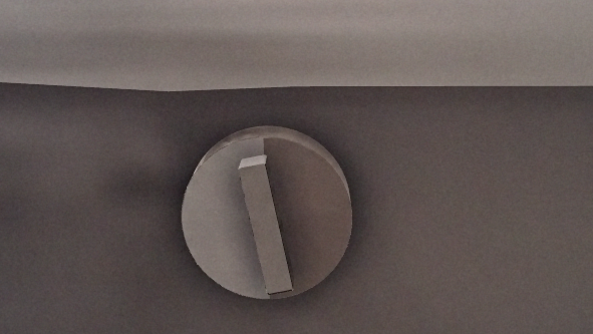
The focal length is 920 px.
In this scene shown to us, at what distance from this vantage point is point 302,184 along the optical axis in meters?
0.217

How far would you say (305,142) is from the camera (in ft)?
0.716

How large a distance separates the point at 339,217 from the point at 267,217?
0.062 feet

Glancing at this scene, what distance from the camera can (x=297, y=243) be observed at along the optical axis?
221 mm

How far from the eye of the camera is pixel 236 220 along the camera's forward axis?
0.722ft

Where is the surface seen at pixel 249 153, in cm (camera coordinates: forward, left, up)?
(21.6, 1.1, 0.3)

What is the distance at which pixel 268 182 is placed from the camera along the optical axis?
0.210 meters

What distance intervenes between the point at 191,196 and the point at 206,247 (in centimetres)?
1.3

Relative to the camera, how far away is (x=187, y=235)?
0.221 metres

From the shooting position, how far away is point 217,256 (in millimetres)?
223

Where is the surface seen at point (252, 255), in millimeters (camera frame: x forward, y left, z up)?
(222, 11, -21)

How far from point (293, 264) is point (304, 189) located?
19 mm

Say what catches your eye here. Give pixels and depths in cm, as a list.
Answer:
- oven knob (296, 203): 21.9 cm

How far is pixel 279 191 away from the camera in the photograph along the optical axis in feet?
0.715
